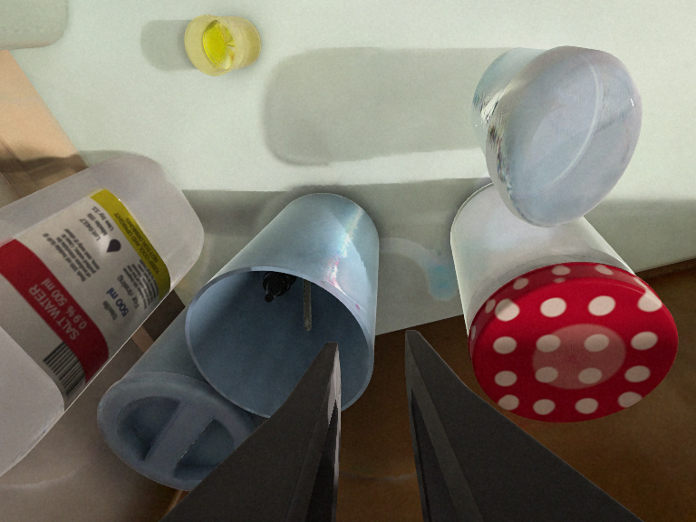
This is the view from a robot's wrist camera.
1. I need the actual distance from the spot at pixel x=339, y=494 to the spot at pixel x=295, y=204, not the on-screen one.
I get 0.182 m.
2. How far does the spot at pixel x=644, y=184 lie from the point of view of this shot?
Around 0.248 m.
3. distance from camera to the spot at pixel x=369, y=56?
It's about 0.233 m away.
